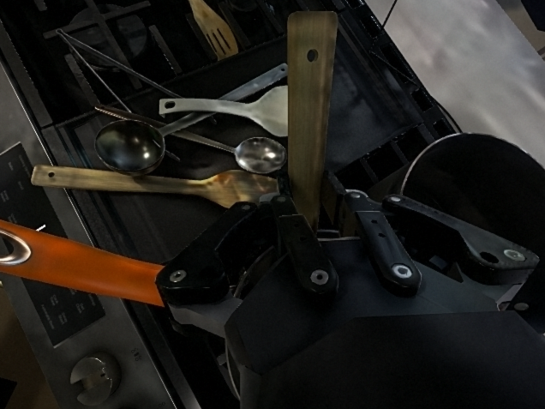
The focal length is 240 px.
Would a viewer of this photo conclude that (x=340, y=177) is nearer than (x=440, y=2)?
Yes

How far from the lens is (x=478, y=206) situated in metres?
0.31

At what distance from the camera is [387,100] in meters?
0.40

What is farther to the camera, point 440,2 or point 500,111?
point 440,2

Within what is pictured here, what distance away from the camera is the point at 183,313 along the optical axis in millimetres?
81

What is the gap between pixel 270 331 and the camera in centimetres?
6.5

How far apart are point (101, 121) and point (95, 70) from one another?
110 millimetres

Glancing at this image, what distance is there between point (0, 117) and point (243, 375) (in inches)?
18.51

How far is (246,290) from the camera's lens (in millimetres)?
298

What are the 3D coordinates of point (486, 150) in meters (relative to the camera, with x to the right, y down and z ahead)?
(0.228, -0.058, 0.256)

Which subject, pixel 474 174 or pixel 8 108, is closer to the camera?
pixel 474 174

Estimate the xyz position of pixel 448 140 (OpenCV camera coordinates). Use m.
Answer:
(0.175, -0.064, 0.239)

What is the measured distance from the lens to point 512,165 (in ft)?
0.84

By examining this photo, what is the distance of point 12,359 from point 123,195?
131.2cm

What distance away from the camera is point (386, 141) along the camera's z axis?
0.37 metres

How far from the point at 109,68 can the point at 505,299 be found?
1.626ft

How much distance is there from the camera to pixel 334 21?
0.389ft
